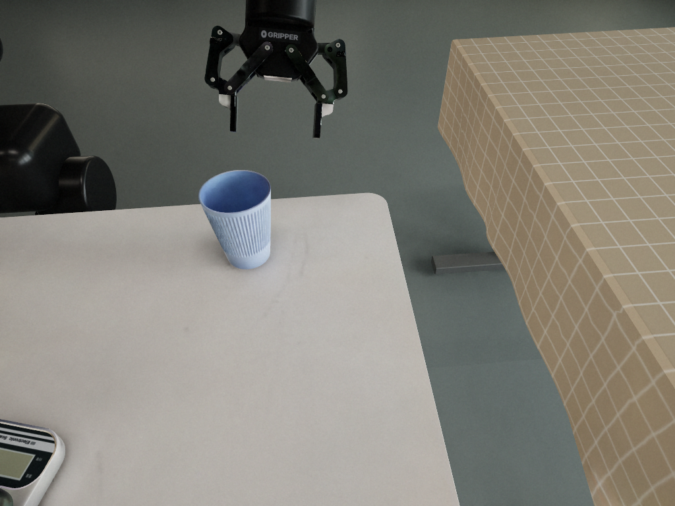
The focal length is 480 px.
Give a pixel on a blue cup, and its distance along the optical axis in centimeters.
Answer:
(236, 224), 53.4 centimeters

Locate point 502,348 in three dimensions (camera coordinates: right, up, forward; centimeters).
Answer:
(47.9, -27.8, 137.9)

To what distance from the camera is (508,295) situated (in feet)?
4.98

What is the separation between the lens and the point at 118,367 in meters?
0.51

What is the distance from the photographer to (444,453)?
43.4 centimetres

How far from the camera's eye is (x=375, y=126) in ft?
7.44

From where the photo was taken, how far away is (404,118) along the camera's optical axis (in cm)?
231.2

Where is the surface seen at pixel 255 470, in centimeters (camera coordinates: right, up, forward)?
(-7.4, -19.6, 42.8)

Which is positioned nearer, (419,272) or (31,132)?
(31,132)

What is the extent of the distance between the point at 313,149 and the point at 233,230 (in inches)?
65.23

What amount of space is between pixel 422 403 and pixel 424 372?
0.04 meters

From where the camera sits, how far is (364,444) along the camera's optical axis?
44.2cm

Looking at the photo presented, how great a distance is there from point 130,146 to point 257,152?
0.60 metres

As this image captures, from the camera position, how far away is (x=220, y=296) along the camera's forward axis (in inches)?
22.55

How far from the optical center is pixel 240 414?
46.6 centimetres

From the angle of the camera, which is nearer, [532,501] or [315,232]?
[315,232]

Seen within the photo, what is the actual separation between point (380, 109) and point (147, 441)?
2171 millimetres

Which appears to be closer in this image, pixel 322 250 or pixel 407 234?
pixel 322 250
